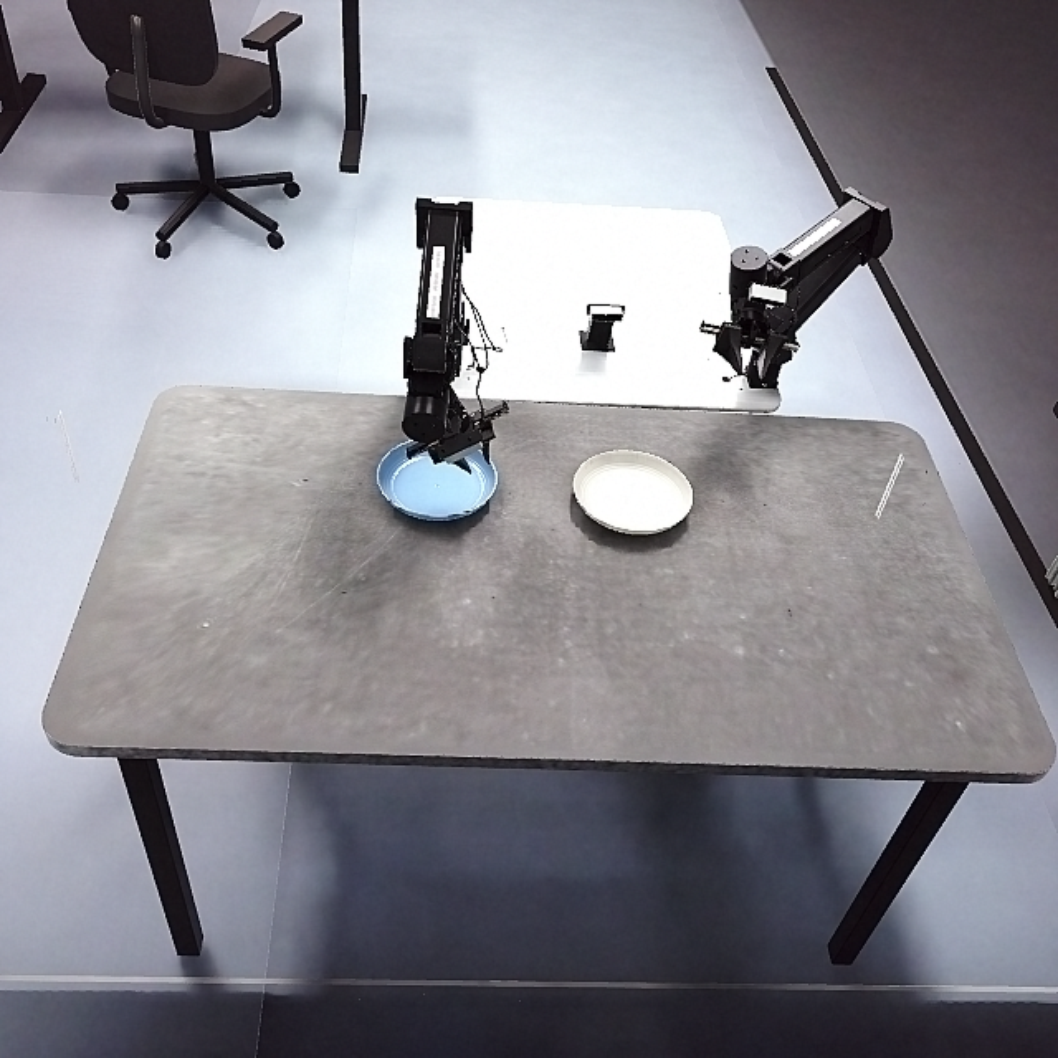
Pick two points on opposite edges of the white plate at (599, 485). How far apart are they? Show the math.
Real size ≈ 19.5 cm
Opposite edges: (575, 492), (692, 492)
Apparent size = 692 - 575 = 117 px
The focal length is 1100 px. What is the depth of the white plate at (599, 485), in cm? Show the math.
Distance = focal length · real size / apparent size = 1100 · 19.5 / 117 = 183.3 cm
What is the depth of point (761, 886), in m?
2.167
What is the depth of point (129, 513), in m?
1.710
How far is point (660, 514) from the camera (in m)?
1.802
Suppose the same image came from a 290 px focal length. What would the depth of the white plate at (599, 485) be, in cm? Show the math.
Distance = focal length · real size / apparent size = 290 · 19.5 / 117 = 48.3 cm
